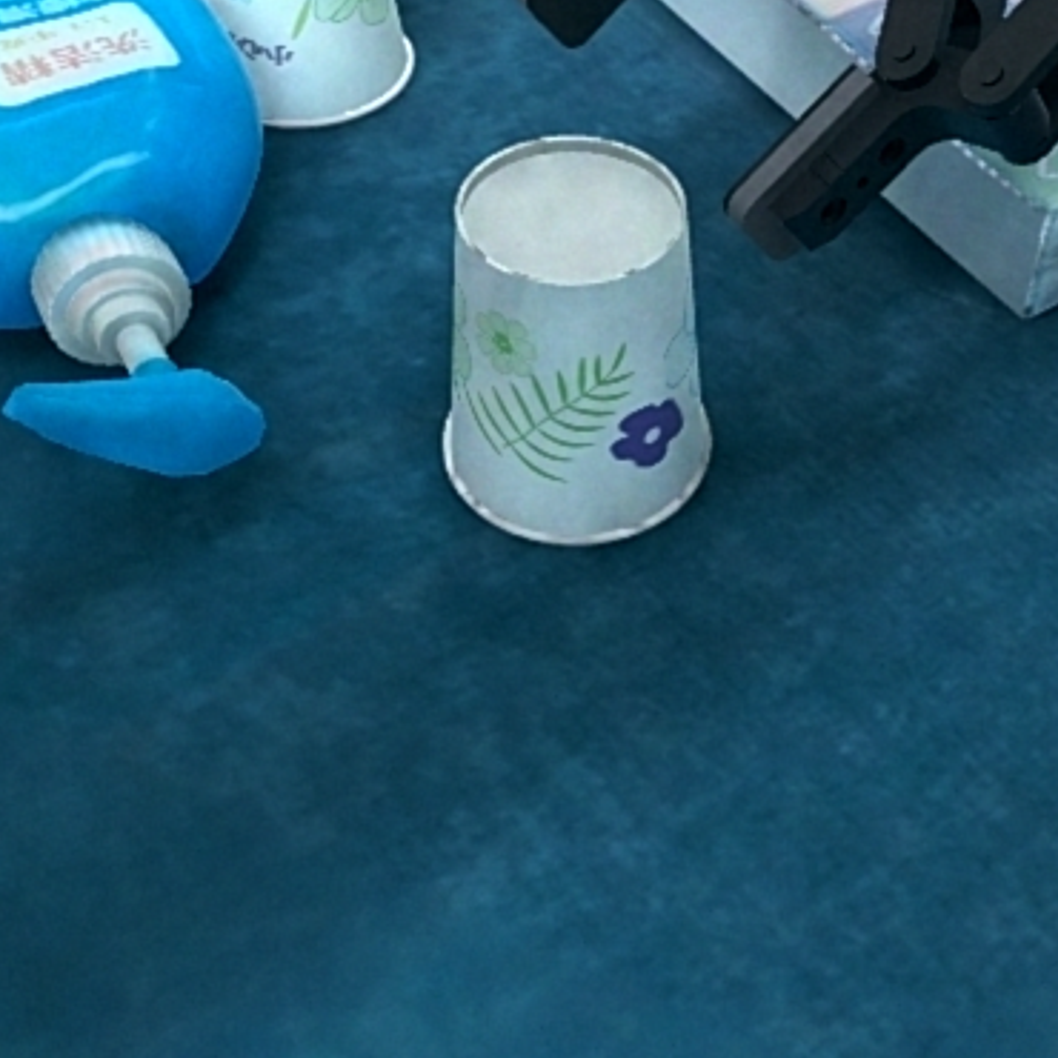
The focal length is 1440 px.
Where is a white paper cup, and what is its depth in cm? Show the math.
Position in the image: (530, 387)
Edge pixels: (577, 137), (577, 545)
Size in the image = 545 - 137 = 408 px
Real size ≈ 10.2 cm
Depth = focal length × real size / size in the image = 1440 × 10.2 / 408 = 36.0 cm
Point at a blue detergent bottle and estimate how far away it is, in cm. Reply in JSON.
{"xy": [87, 35], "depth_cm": 39.9}
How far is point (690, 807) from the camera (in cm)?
32.2
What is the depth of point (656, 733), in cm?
33.3
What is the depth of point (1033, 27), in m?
0.257
